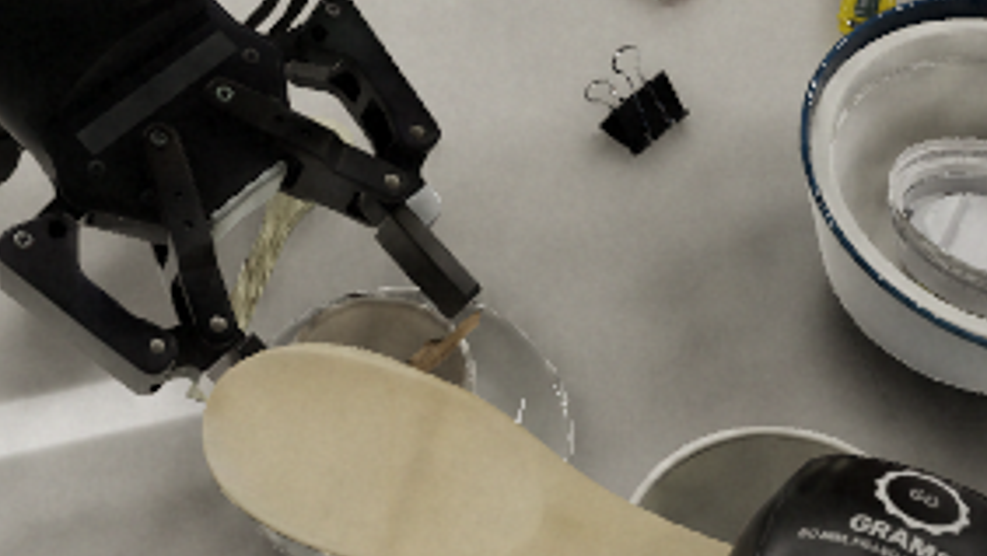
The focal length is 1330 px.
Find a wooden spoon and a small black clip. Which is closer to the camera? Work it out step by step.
Wooden spoon: at (281, 431), depth ≈ 34.1 cm
Small black clip: at (652, 103), depth ≈ 56.5 cm
Depths: 34.1 < 56.5
Closer to the camera: wooden spoon
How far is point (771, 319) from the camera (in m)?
0.53
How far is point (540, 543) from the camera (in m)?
0.33
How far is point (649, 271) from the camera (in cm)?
53.5
